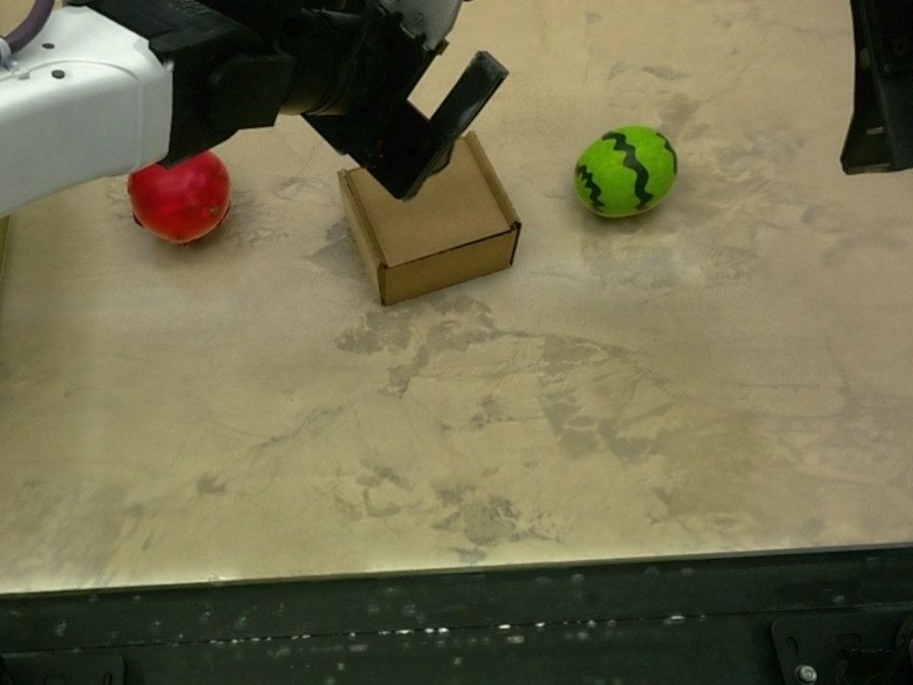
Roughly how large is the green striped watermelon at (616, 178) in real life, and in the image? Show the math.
Actual size ≈ 8.1 cm
Edge pixels: (584, 203), (668, 140)
Size in the image = √((668 − 584)² + (203 − 140)²) = 105 px
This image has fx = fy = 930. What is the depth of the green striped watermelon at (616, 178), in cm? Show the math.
Distance = focal length × actual size / size in the image = 930 × 8.1 / 105 = 71.7 cm
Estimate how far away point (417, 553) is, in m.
0.66
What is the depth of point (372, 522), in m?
0.67
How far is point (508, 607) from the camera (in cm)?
64.4
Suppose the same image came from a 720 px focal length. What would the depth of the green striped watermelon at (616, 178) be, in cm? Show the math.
Distance = focal length × actual size / size in the image = 720 × 8.1 / 105 = 55.5 cm
